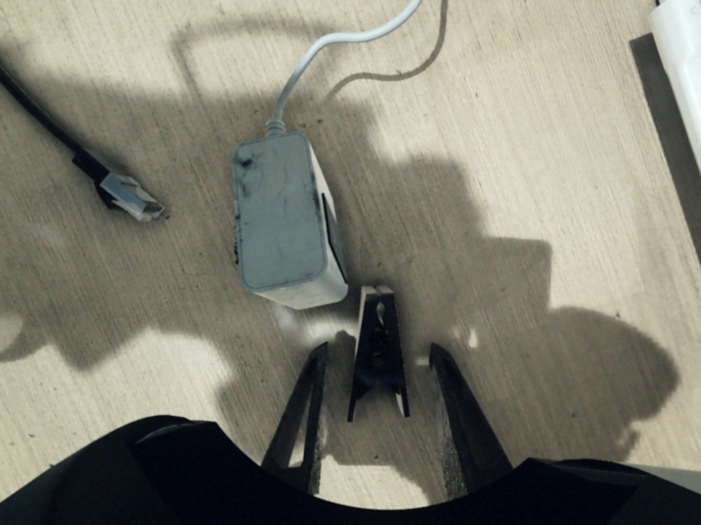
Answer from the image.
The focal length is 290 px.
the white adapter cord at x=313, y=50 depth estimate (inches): 4.4
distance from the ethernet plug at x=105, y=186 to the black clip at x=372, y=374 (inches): 5.8
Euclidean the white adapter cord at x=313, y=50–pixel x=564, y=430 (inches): 8.3
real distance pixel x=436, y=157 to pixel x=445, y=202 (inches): 0.9
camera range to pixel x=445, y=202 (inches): 5.5
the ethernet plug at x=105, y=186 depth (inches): 5.4
